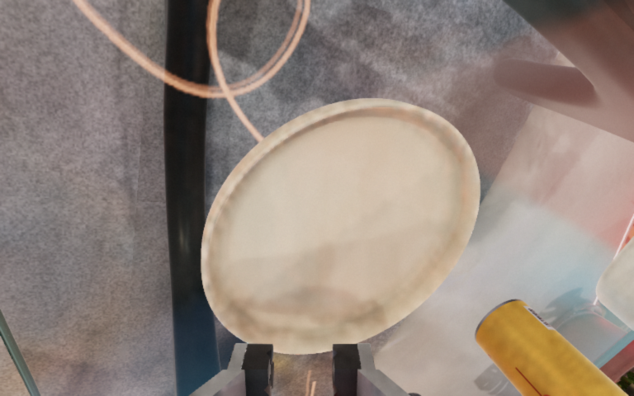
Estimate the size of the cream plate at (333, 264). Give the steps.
Real size: about 19.6 cm
Opposite edges: (230, 332), (444, 118)
Apparent size = sqrt((444 - 230)^2 + (332 - 118)^2) = 303 px
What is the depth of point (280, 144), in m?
0.231
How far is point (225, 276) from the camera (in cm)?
26.3
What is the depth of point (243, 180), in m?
0.233
